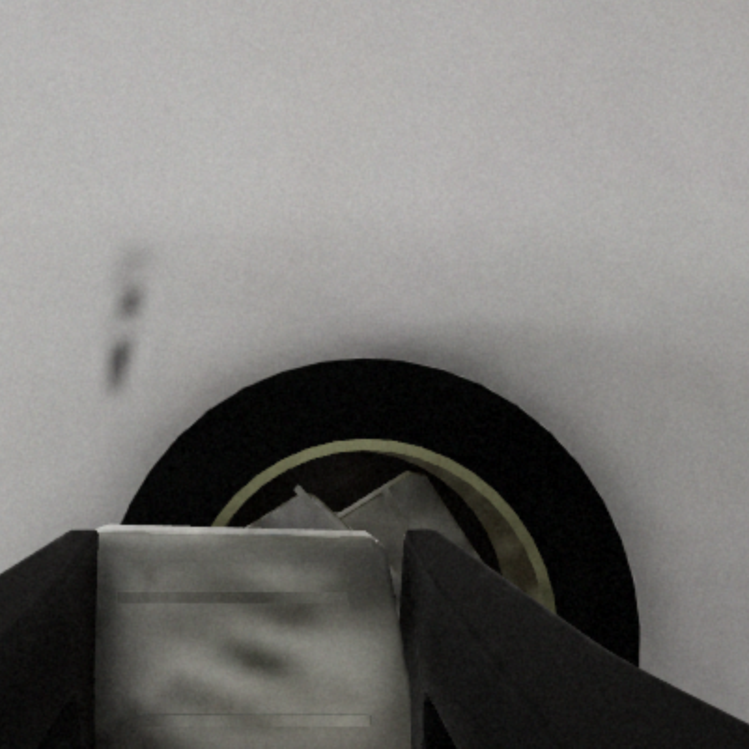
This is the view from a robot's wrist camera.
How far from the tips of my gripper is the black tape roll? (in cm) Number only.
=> 3.1
